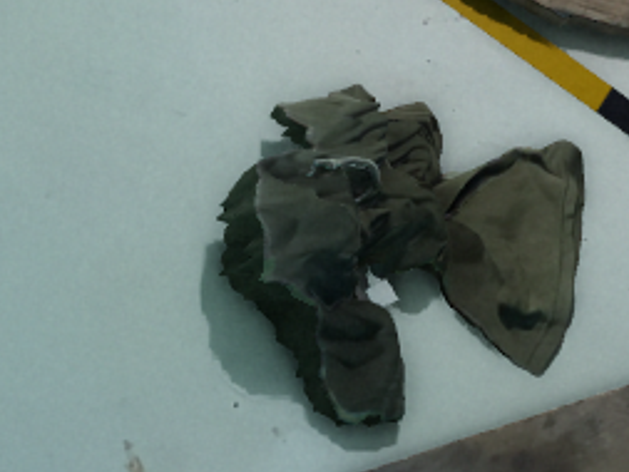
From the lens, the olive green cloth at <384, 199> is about 5 ft away.
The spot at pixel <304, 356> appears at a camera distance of 5 ft.
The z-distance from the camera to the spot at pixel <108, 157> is 5 ft.
